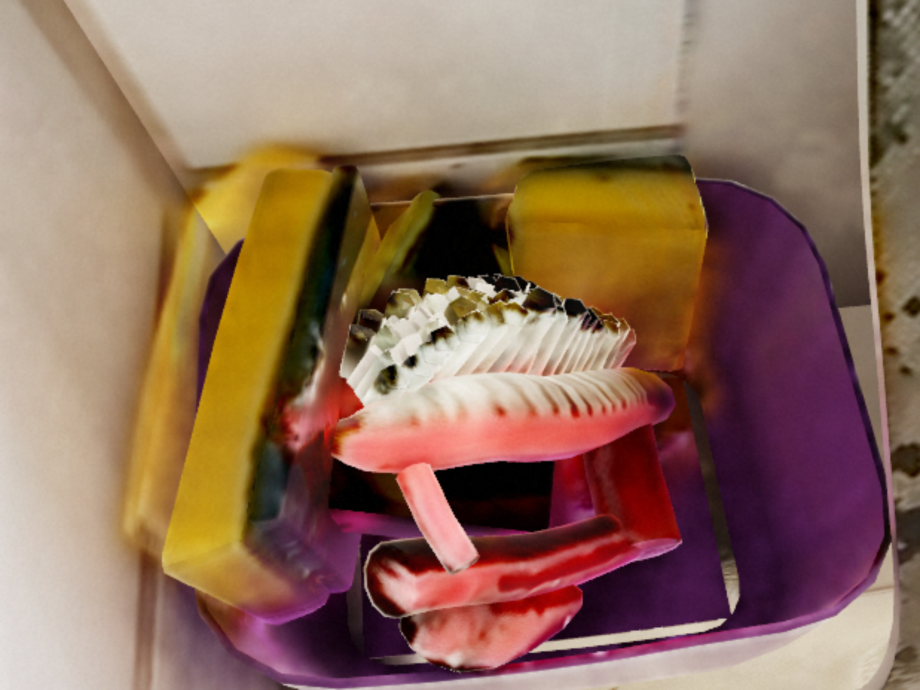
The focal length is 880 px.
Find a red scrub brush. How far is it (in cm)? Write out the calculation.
Pixel: (537, 369)
Opposite edges: (466, 278), (555, 634)
Apparent size = sqrt((555 - 466)^2 + (634 - 278)^2) = 367 px
Actual size ≈ 8.4 cm
Depth = focal length * actual size / apparent size = 880 * 8.4 / 367 = 20.1 cm
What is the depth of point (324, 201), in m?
0.216
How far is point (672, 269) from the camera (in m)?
0.253
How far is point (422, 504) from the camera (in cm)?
15.4
